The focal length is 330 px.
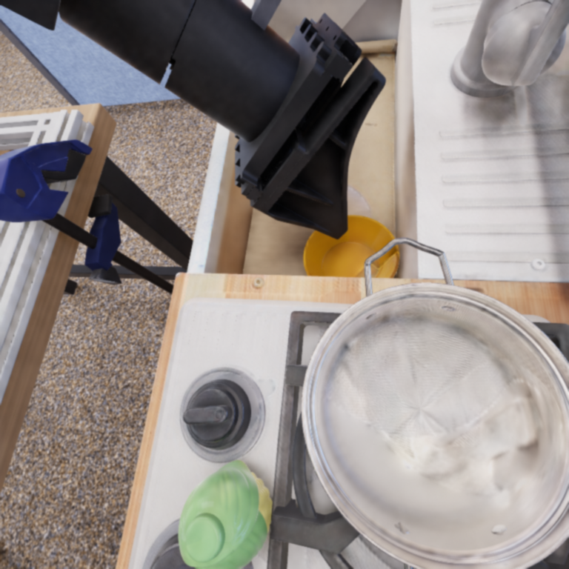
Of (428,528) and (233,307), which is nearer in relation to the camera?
(428,528)

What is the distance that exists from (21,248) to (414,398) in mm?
280

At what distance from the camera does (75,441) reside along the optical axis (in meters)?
0.76

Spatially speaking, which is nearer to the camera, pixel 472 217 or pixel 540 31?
pixel 540 31

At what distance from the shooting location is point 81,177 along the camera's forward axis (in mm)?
290

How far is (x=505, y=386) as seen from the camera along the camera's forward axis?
0.14 meters

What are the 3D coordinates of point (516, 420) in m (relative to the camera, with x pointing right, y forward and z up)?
(0.097, 0.138, -0.057)

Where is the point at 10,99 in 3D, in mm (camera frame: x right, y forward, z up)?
(-1031, 1231, 694)

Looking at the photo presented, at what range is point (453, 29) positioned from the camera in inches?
10.00

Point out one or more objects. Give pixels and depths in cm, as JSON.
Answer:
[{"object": "tap lever", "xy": [533, 47], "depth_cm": 16.6}, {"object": "stove knob", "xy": [207, 413], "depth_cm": 16.2}]

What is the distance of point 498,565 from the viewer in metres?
0.10

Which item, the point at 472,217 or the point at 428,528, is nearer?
the point at 428,528

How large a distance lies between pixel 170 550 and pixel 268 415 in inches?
2.95

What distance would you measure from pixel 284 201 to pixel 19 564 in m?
0.98

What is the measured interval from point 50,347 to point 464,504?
994mm

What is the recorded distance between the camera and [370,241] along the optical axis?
11.87 inches

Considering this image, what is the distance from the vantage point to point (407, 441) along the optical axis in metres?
0.14

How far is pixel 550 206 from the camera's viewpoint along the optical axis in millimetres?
196
